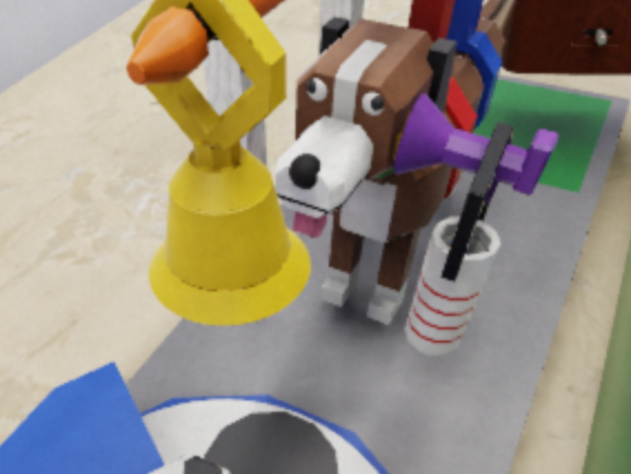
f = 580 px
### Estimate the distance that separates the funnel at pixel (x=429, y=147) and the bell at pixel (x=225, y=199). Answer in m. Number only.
0.088

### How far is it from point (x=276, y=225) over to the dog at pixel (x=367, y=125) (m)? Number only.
0.069

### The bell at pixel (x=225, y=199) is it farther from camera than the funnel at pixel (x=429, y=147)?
no

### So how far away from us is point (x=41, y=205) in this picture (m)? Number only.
0.396

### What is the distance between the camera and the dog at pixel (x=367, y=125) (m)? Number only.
0.187

